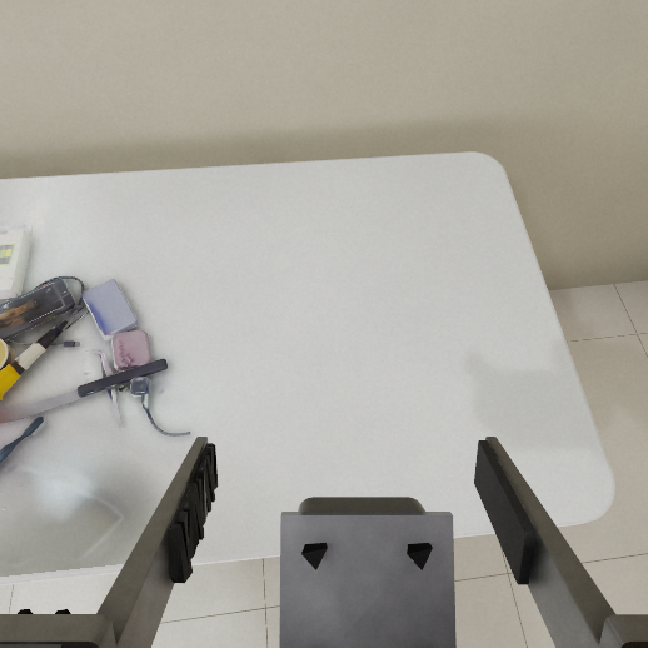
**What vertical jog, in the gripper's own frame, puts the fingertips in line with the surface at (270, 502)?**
Move 0.284 m down.

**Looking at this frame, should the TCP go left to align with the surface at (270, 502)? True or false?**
True

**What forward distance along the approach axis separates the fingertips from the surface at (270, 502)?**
0.332 m along the approach axis.

